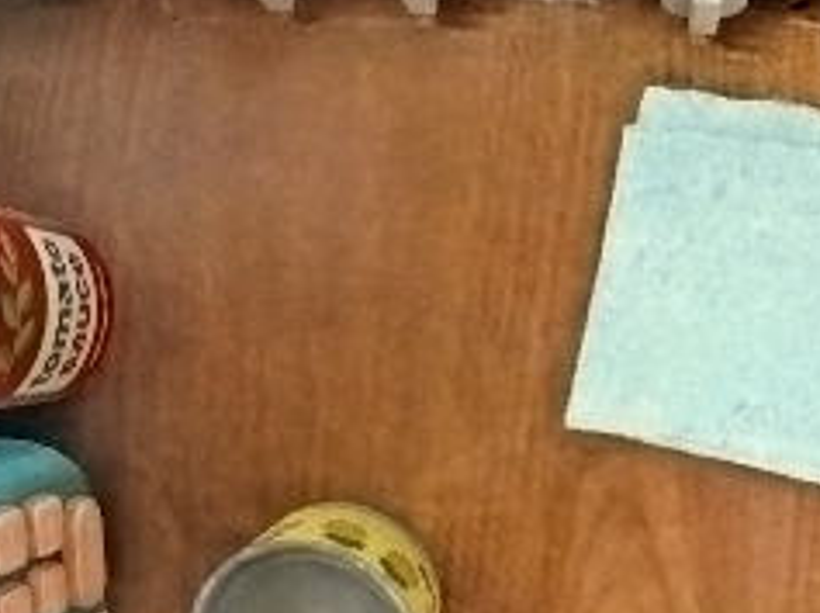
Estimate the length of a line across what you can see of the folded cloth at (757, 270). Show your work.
Physical size ≈ 12.1 cm
Endpoints: (716, 457), (795, 104)
Size in pixels = √((795 − 716)² + (457 − 104)²) = 362 px
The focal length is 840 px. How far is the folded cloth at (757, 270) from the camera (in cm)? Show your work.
Distance = focal length × physical size / size in pixels = 840 × 12.1 / 362 = 28.1 cm
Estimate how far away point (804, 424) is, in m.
0.261
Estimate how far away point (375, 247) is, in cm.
26.8
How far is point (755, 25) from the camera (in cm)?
27.2
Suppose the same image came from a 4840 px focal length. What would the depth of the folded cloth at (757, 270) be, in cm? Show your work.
Distance = focal length × physical size / size in pixels = 4840 × 12.1 / 362 = 161.8 cm
